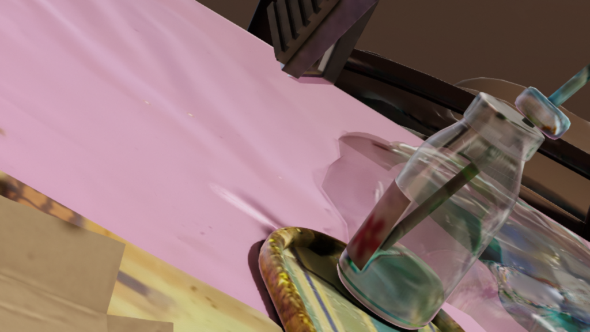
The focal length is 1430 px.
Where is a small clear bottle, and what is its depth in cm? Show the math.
Position in the image: (481, 188)
Endpoints: (368, 308), (516, 111)
Apparent span = √((516 - 368)² + (308 - 111)²) = 246 px
True span ≈ 10.0 cm
Depth = focal length · true span / apparent span = 1430 · 10.0 / 246 = 58.1 cm
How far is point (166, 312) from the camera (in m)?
0.473
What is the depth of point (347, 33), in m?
0.426
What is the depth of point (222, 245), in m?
0.566
